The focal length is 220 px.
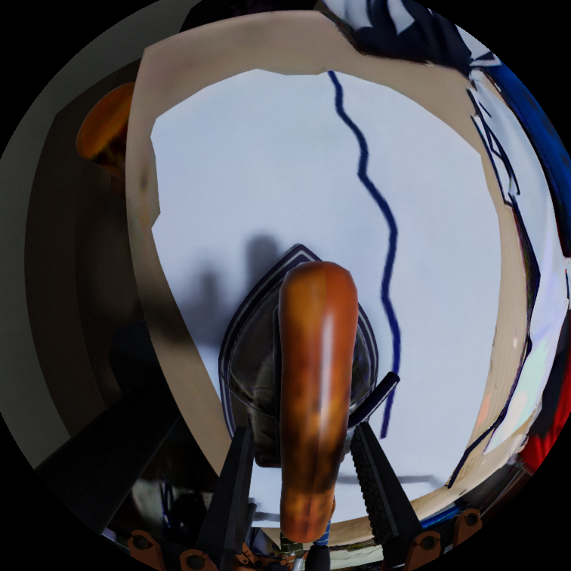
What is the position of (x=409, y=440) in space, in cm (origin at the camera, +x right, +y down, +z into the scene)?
(16.2, 20.3, 19.6)

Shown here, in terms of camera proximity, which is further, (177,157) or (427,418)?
(427,418)

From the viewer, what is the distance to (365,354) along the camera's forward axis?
0.16 metres

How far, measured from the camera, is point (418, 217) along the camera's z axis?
0.17 metres

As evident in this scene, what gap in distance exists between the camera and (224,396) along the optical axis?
0.584ft

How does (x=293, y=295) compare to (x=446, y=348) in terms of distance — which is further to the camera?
(x=446, y=348)

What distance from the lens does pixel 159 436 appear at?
0.35 metres

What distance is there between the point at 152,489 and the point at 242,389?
0.73 metres

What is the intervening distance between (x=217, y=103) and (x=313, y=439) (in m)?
0.29

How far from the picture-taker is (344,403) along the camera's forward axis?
0.07 meters

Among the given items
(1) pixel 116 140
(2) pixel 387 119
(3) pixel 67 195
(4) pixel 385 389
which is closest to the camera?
(4) pixel 385 389

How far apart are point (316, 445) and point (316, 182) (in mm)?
187

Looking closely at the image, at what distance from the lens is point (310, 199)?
177 mm

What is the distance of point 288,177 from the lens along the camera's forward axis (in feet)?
0.57

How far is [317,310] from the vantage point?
0.07 meters

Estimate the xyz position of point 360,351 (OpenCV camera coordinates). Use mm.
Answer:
(57, 51, 152)
